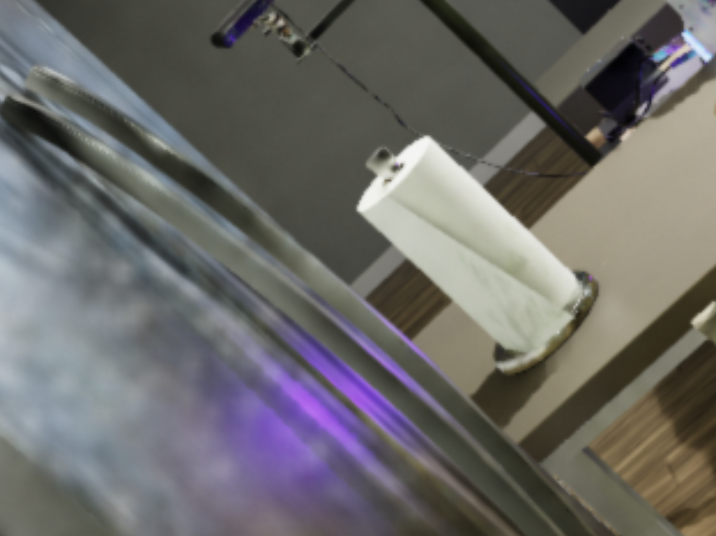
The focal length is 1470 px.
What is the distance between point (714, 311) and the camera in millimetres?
1633

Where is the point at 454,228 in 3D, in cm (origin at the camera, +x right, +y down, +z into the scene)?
(12.7, -5.2, 196.7)

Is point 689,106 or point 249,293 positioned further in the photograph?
point 689,106

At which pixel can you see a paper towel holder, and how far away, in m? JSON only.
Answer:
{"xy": [507, 366], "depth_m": 2.039}

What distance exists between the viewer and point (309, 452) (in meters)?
1.17

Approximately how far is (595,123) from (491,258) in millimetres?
1115

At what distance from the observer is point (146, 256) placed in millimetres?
1205

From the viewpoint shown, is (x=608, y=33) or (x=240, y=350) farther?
(x=608, y=33)

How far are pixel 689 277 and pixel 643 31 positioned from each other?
123.0 cm

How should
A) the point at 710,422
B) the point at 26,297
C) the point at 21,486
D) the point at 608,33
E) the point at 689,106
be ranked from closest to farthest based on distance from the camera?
the point at 21,486
the point at 26,297
the point at 689,106
the point at 608,33
the point at 710,422

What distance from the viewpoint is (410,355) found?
1345 millimetres

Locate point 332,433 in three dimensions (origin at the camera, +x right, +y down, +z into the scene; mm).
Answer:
(-22, 138, 1236)

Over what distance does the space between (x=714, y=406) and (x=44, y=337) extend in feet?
9.35

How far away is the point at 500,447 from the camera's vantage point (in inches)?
53.96

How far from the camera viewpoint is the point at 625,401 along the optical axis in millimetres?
1999

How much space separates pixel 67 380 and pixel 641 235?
4.078ft

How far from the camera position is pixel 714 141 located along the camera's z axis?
2.10m

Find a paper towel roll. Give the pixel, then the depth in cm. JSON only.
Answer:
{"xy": [440, 203], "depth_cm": 195.9}

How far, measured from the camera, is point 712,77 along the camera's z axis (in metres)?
2.31
